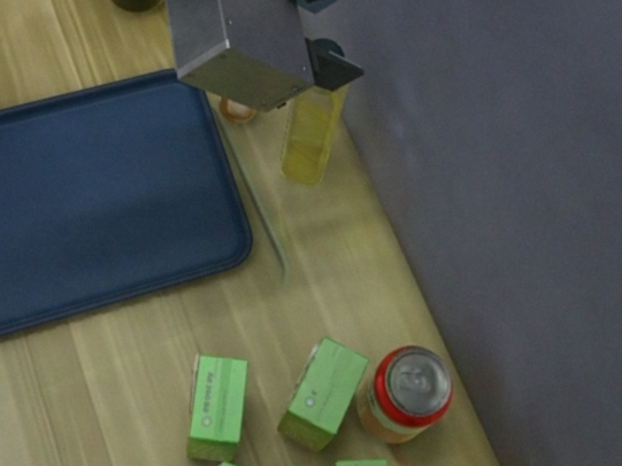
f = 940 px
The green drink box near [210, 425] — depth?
around 69.8 centimeters
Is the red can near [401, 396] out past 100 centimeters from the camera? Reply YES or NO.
NO
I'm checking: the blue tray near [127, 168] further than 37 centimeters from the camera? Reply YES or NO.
YES
